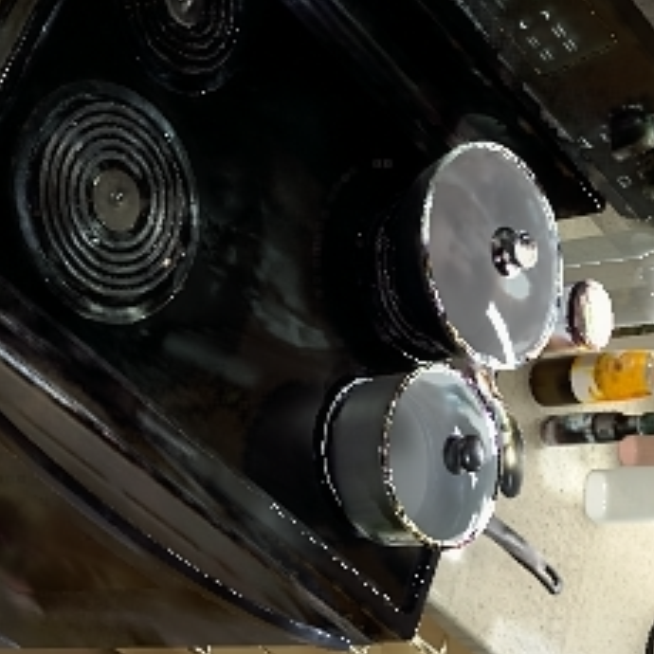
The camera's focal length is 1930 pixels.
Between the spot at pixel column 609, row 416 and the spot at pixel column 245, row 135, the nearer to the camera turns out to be the spot at pixel column 245, row 135.
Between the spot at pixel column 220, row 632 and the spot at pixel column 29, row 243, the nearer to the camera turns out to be the spot at pixel column 29, row 243.
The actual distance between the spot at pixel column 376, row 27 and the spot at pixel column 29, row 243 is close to fifty-six centimetres.
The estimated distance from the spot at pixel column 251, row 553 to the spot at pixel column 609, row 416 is fifty-six centimetres.
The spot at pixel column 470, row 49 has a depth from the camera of two hundred sixteen centimetres.
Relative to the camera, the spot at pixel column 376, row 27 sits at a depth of two hundred sixteen centimetres.
